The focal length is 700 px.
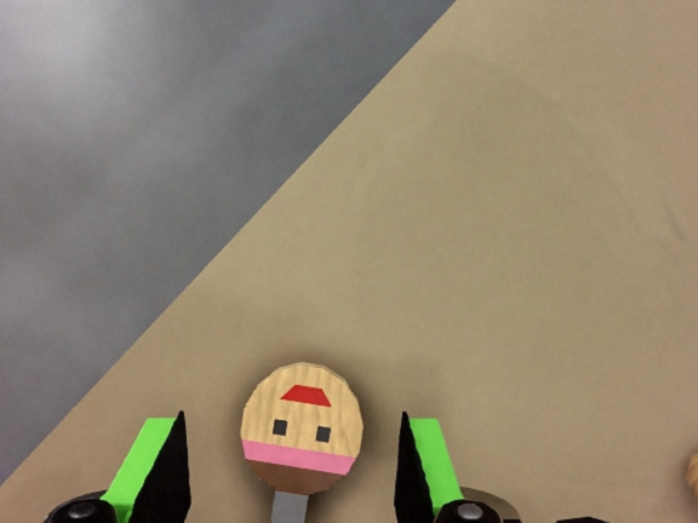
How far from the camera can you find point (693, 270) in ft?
0.723

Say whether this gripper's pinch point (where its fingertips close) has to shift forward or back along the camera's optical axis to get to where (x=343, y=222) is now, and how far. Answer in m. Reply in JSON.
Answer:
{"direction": "forward", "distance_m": 0.044}

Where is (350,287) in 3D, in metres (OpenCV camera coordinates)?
(0.001, 0.008, 0.218)

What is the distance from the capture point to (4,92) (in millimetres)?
1118

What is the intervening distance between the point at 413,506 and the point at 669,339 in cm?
11.6

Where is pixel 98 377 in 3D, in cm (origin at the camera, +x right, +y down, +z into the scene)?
(-39.8, 18.4, 110.2)

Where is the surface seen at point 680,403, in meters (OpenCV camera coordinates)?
(0.102, 0.044, 0.218)

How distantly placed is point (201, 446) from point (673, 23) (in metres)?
0.199

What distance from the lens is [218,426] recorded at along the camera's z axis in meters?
0.216

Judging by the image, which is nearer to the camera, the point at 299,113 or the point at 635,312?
the point at 635,312

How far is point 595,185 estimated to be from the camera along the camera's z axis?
221 mm

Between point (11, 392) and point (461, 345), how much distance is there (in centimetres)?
106.5

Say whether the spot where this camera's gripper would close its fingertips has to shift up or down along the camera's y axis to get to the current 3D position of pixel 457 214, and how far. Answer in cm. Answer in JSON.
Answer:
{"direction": "up", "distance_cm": 6.3}

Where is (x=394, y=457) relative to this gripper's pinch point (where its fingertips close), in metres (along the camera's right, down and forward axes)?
(0.028, 0.012, 0.041)

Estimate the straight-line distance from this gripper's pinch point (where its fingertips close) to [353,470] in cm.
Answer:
4.6

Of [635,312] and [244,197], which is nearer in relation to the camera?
[635,312]

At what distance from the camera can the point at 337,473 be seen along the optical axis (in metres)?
0.207

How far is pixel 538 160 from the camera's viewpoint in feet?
0.725

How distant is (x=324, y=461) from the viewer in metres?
0.207

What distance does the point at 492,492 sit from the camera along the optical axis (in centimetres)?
21.6

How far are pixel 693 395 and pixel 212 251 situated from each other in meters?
0.954

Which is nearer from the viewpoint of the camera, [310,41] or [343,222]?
[343,222]

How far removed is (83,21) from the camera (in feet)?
3.693

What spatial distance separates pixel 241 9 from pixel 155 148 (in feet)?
0.873

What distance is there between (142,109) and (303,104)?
0.260 meters
